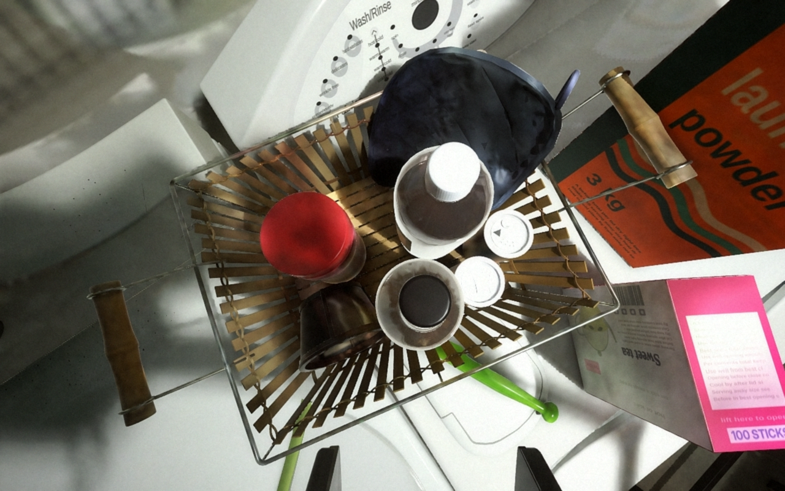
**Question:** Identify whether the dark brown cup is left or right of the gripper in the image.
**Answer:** Left.

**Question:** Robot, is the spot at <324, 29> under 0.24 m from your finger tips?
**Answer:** No.

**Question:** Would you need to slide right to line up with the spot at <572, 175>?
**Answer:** Yes.

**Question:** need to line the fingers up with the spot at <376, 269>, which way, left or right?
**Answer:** Left.

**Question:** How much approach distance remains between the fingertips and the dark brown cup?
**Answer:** 0.154 m.

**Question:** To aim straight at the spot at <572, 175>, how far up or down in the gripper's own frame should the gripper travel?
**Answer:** 0.103 m up.

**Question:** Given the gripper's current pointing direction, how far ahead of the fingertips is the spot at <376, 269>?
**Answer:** 0.264 m.

